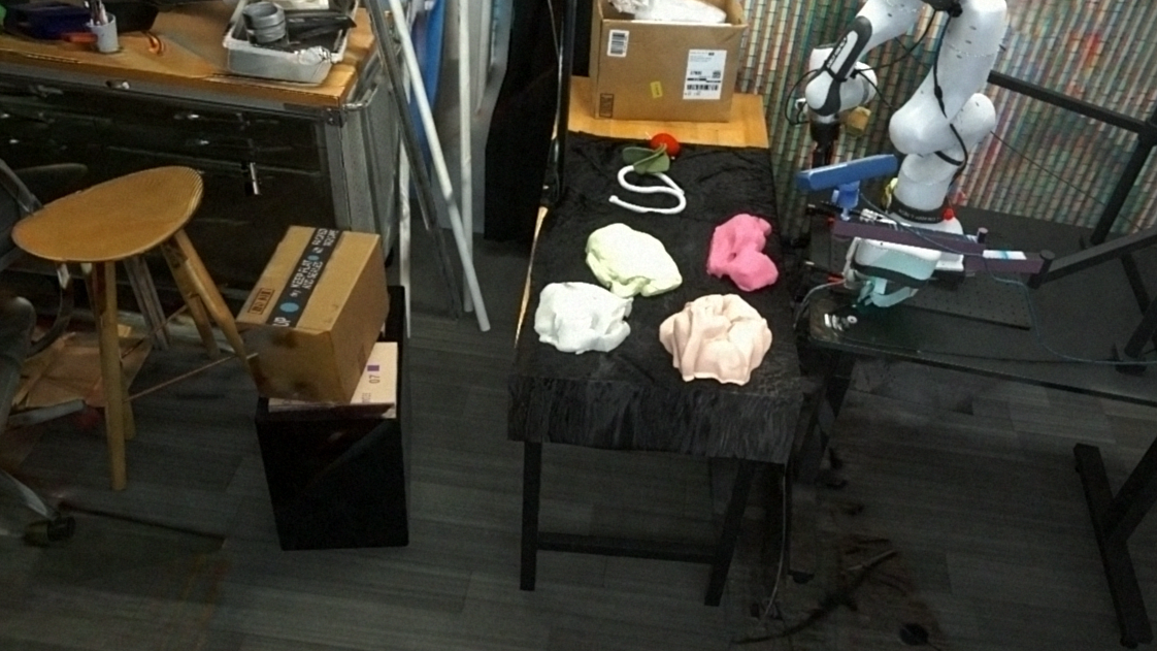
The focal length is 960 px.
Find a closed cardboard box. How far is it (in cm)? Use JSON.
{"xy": [342, 312], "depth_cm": 213.5}
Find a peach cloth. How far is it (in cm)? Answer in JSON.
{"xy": [714, 329], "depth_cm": 197.4}
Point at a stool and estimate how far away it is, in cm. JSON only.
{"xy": [163, 195], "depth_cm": 241.2}
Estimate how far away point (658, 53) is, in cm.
258.8
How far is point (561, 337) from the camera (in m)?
2.001
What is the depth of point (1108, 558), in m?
2.687
